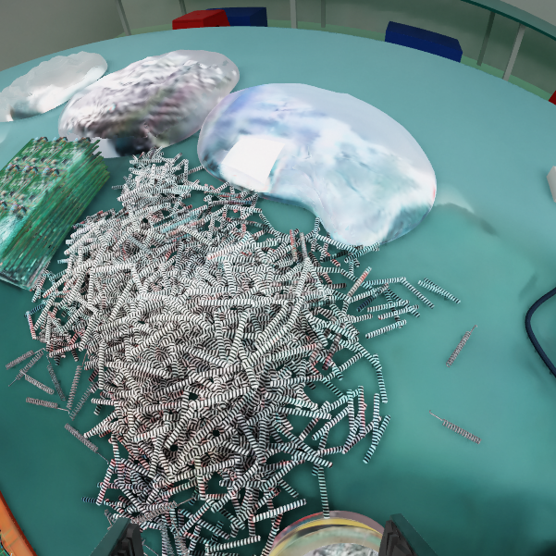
A string stretched from the spot at pixel (169, 168) to the plastic bag at (250, 144) would measure 0.10 meters.
A string stretched from the spot at pixel (92, 215) to the spot at pixel (508, 216) would measure 0.51 meters.
A string stretched from the spot at pixel (437, 423) to the spot at pixel (413, 515) would measure 0.08 meters.
A string stretched from the spot at pixel (502, 509) to the spot at pixel (471, 389) would measure 0.11 meters.
